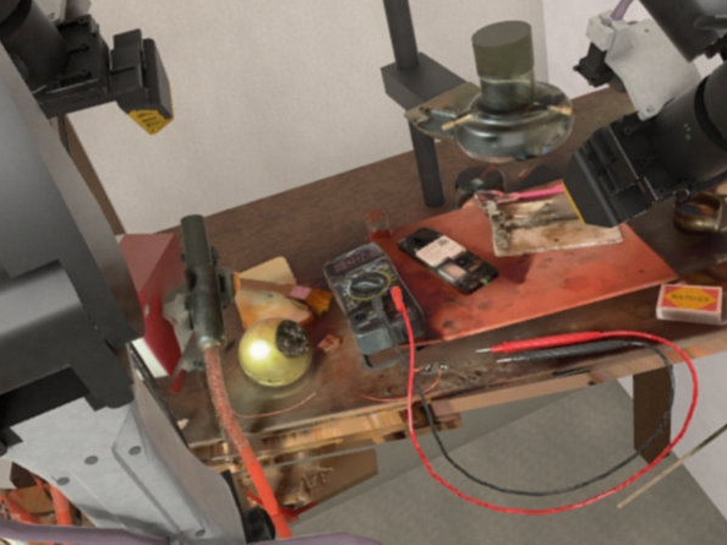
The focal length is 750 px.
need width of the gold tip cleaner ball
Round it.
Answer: 7cm
